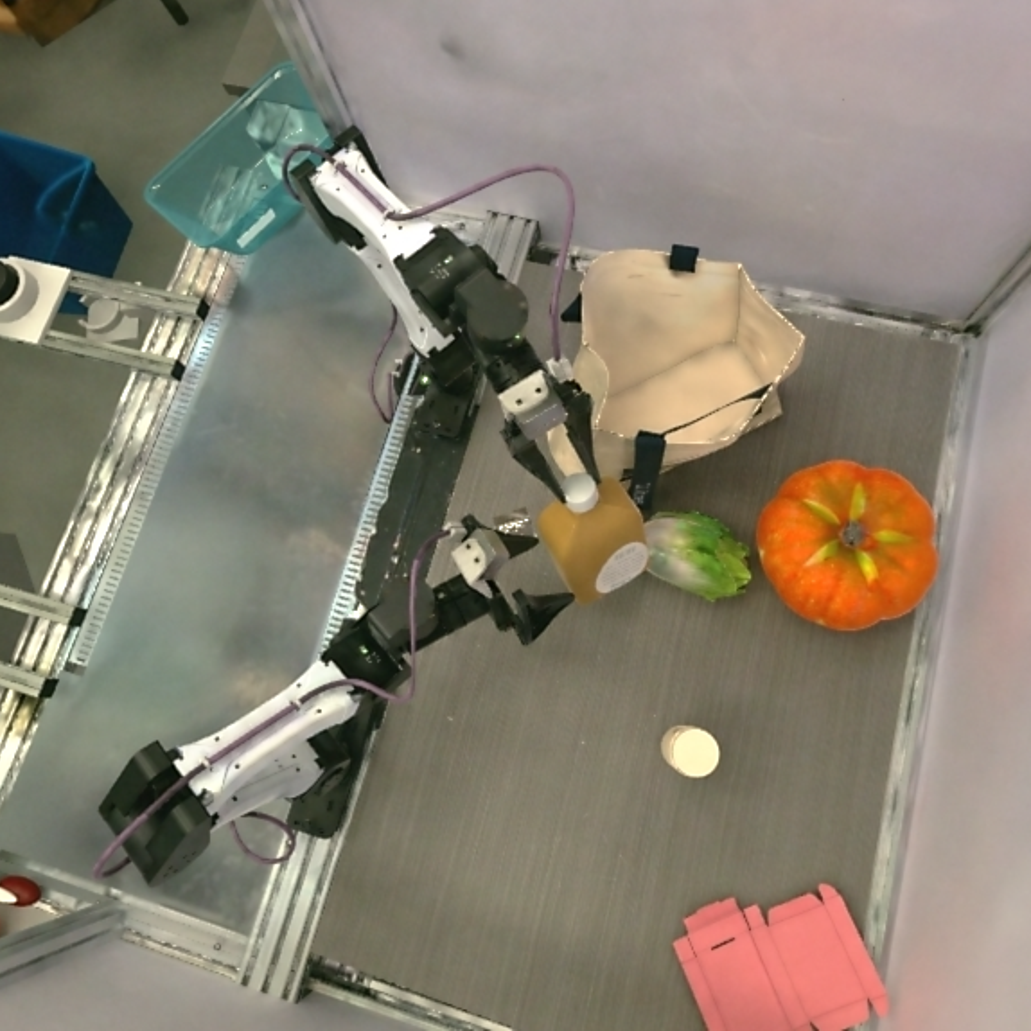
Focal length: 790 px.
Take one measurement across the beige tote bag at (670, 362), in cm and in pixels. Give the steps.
Actual size ≈ 31.4 cm
Endpoints: (595, 258), (729, 443)
Size in the image = sqrt((729 - 595)^2 + (443 - 258)^2) = 228 px
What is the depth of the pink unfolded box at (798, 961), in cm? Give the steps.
Actual size ≈ 23.2 cm
Endpoints: (688, 977), (867, 952)
Size in the image = sqrt((867 - 688)^2 + (977 - 952)^2) = 181 px
Depth = focal length * actual size / size in the image = 790 * 23.2 / 181 = 101.3 cm
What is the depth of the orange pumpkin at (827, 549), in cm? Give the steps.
Actual size ≈ 22.7 cm
Endpoints: (763, 569), (933, 518)
Size in the image = sqrt((933 - 763)^2 + (569 - 518)^2) = 177 px
Depth = focal length * actual size / size in the image = 790 * 22.7 / 177 = 101.3 cm
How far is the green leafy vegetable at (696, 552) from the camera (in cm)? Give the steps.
Actual size ≈ 11.4 cm
Endpoints: (681, 587), (712, 517)
Size in the image = sqrt((712 - 681)^2 + (587 - 517)^2) = 77 px
Depth = focal length * actual size / size in the image = 790 * 11.4 / 77 = 117.0 cm
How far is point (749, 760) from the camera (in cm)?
110.0
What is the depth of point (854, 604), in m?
1.019
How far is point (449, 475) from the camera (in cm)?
124.4
